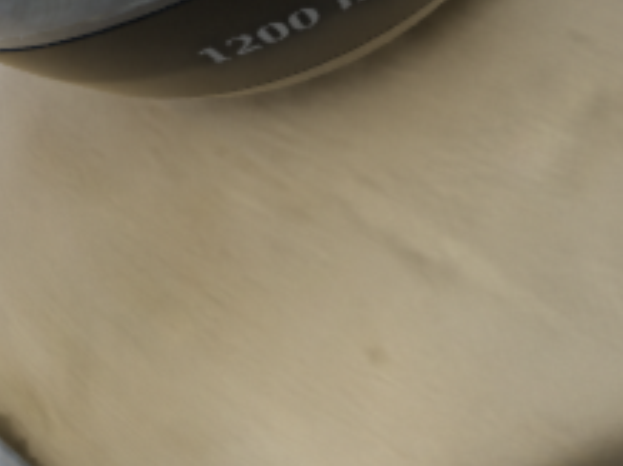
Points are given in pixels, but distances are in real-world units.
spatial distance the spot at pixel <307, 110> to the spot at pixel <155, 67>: 4.2 centimeters
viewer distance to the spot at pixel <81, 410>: 12.0 centimeters
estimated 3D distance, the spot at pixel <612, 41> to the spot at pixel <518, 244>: 4.5 centimeters
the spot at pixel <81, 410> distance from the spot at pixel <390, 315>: 7.8 centimeters
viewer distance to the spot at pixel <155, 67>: 7.1 centimeters
